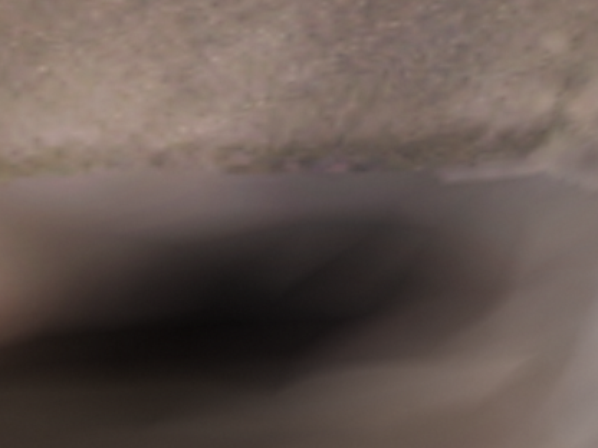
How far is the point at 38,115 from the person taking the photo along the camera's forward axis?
2.440 feet

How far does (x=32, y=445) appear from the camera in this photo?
2.777ft

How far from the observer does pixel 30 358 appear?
0.809m

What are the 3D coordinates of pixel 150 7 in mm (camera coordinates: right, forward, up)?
(-35, 727, 51)

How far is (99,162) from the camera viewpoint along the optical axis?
75.6 cm

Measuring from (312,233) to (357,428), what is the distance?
0.342ft

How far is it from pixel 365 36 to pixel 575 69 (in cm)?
5.8

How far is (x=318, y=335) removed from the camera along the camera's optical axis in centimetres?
82.2

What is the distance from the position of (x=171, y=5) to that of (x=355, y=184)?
7.8cm

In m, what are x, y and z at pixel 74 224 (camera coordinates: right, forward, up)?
(-0.056, 0.770, 0.000)

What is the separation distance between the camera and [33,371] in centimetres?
81.3

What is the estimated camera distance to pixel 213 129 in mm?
756

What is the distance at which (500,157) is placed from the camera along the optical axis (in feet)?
2.559

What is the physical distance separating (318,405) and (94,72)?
0.157m

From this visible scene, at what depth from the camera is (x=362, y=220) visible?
0.786 m

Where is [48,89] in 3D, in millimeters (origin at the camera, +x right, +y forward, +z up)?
(-60, 739, 32)
